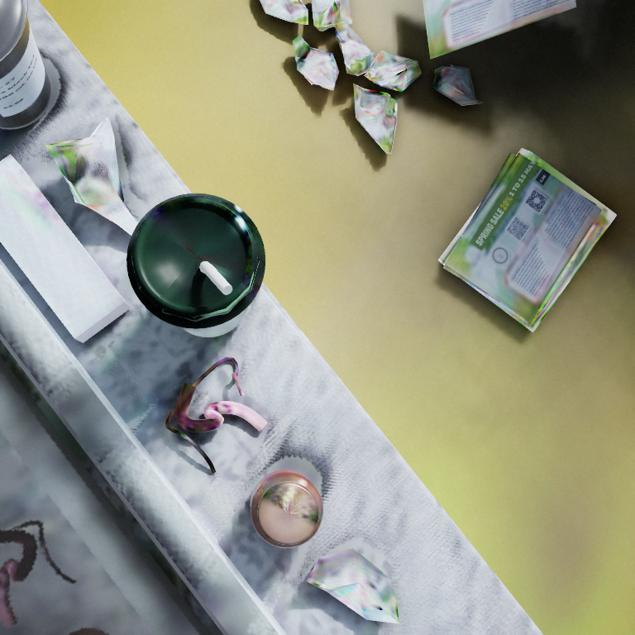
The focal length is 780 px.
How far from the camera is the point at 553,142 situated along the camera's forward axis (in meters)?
0.81

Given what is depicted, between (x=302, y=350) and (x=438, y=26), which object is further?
(x=438, y=26)

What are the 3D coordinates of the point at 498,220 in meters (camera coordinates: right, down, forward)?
(0.179, -0.096, 0.766)

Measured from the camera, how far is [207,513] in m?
0.56

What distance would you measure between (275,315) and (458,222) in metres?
0.28

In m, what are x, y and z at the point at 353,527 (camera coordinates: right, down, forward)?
(0.026, 0.152, 0.564)

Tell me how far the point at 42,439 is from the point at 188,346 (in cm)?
14.2

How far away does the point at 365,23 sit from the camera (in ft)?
2.64

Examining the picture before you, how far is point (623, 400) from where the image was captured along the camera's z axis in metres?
0.77

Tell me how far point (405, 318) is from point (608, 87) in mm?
333

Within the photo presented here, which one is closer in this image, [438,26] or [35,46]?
[35,46]

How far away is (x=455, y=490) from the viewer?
2.448ft

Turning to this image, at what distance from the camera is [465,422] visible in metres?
0.76

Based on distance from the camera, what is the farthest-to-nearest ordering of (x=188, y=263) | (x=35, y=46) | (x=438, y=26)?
(x=438, y=26) > (x=35, y=46) > (x=188, y=263)

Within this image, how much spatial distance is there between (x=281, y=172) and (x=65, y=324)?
0.31m

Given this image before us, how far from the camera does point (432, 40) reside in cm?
75.2

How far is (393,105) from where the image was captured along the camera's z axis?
0.79 m
